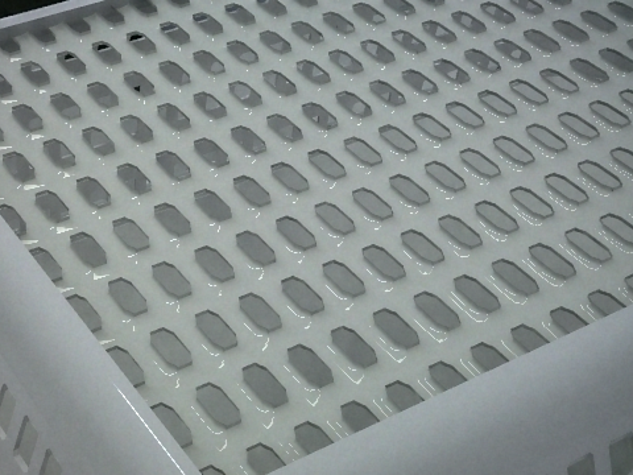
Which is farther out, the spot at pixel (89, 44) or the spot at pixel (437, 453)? The spot at pixel (89, 44)
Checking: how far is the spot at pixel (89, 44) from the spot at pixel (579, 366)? 16.5 cm
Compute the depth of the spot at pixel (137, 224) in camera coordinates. 28.8 cm
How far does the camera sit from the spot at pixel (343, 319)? 26.5 cm
